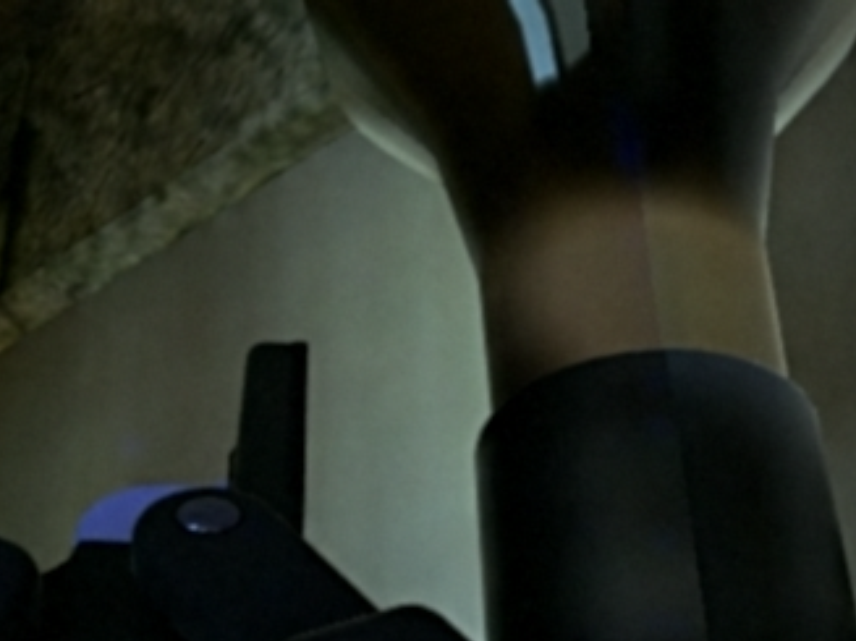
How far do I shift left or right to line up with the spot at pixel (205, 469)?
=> 5.7 cm left
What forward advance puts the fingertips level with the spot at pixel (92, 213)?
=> 22.4 cm
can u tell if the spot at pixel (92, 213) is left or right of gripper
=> Left
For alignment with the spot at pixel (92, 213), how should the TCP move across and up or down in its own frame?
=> 9.0 cm left / 5.7 cm down
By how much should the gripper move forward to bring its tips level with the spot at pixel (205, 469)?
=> 14.8 cm
